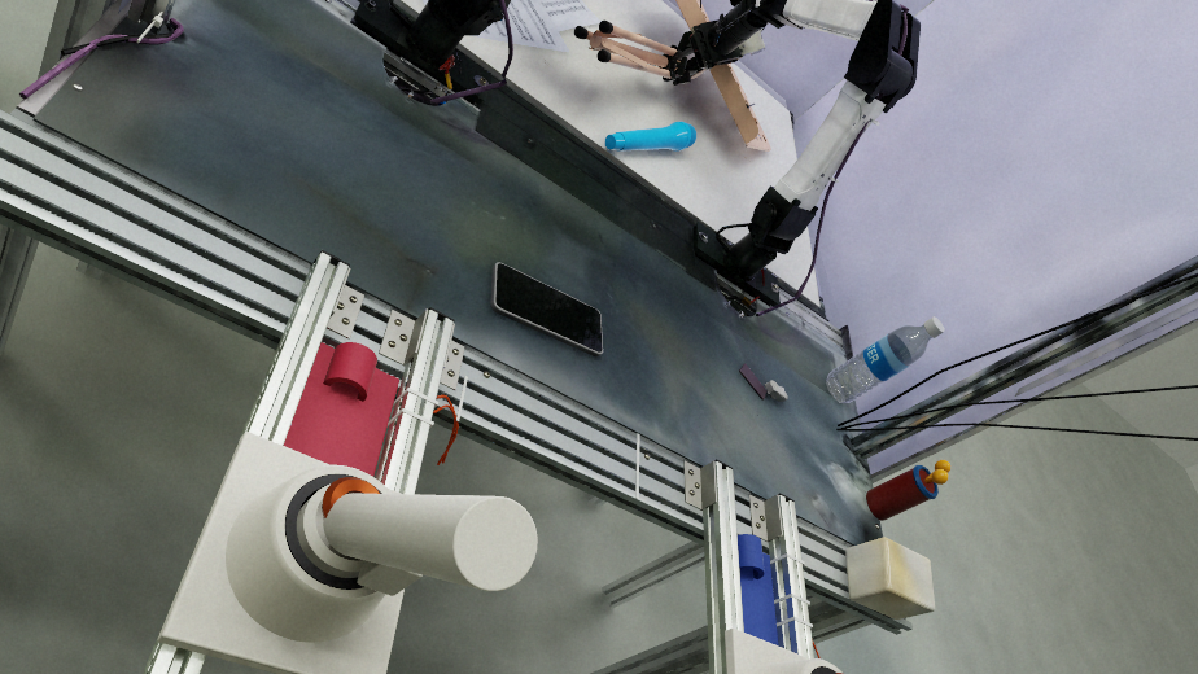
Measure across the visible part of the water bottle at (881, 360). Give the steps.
Actual size ≈ 21.4 cm
Edge pixels: (831, 394), (941, 322)
Size in the image = √((941 − 831)² + (394 − 322)²) = 131 px
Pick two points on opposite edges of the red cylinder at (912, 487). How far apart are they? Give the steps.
Actual size ≈ 13.2 cm
Edge pixels: (868, 507), (948, 471)
Size in the image = √((948 − 868)² + (507 − 471)²) = 88 px
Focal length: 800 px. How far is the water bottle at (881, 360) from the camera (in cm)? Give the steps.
Depth = focal length × actual size / size in the image = 800 × 21.4 / 131 = 130.7 cm
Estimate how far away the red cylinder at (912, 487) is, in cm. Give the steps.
Depth = focal length × actual size / size in the image = 800 × 13.2 / 88 = 120.0 cm
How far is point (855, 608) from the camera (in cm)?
116.4
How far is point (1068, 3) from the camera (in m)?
1.48
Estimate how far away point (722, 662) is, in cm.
87.5
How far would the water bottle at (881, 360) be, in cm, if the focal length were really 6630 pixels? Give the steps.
Depth = focal length × actual size / size in the image = 6630 × 21.4 / 131 = 1083.1 cm
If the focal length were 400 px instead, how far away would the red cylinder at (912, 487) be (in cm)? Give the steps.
Depth = focal length × actual size / size in the image = 400 × 13.2 / 88 = 60.0 cm
